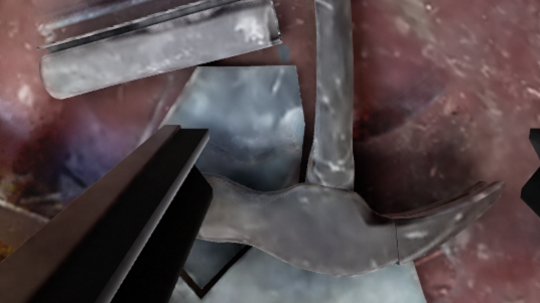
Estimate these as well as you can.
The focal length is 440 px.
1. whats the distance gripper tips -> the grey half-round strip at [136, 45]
~0.120 m
